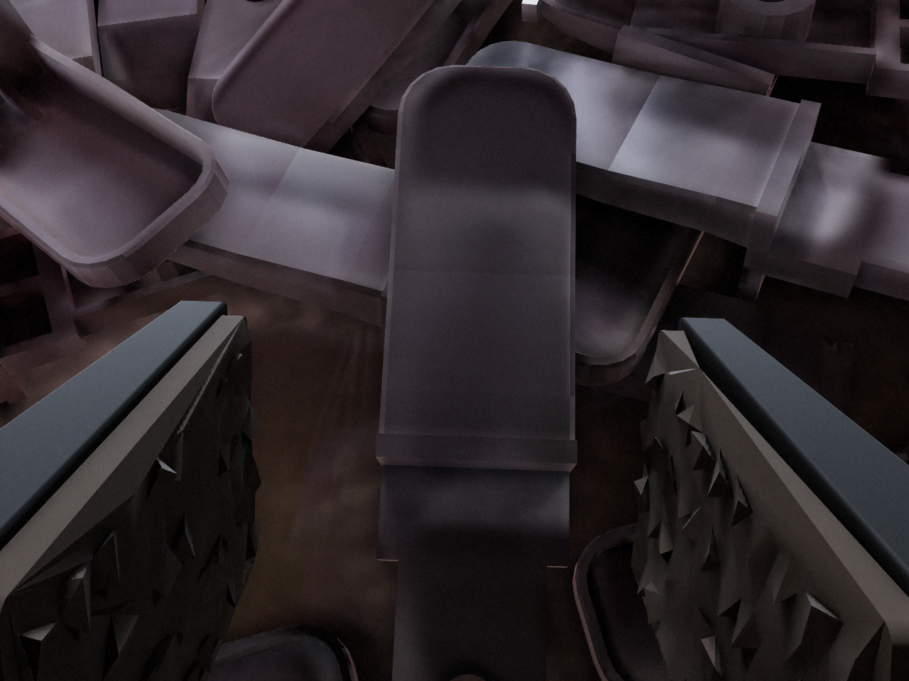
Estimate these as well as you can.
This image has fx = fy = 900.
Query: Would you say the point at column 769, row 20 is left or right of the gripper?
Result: right
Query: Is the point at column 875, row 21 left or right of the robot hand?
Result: right
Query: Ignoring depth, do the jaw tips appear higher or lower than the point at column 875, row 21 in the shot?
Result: lower
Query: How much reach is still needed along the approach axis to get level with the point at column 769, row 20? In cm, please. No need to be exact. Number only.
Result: 5
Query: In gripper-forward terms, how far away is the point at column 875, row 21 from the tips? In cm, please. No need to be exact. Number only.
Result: 5
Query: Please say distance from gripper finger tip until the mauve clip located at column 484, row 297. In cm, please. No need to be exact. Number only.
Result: 2
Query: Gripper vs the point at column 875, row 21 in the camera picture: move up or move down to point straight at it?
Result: up
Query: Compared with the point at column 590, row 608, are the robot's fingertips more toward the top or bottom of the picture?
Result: top
